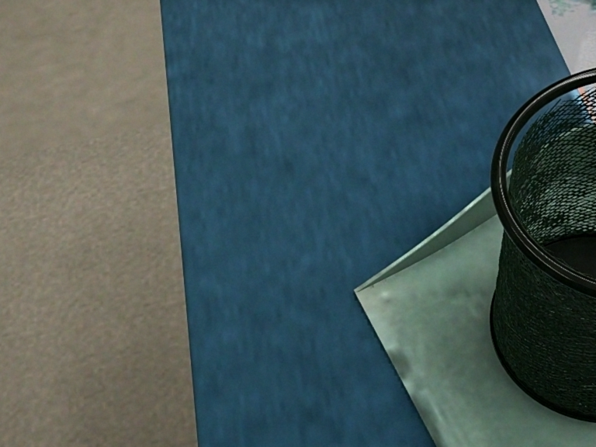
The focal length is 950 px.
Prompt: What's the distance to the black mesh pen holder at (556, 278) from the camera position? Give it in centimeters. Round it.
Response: That's 28 centimeters.

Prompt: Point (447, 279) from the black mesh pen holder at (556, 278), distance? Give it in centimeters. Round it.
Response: Somewhere around 12 centimeters.

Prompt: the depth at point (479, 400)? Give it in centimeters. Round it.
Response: Close to 36 centimeters.

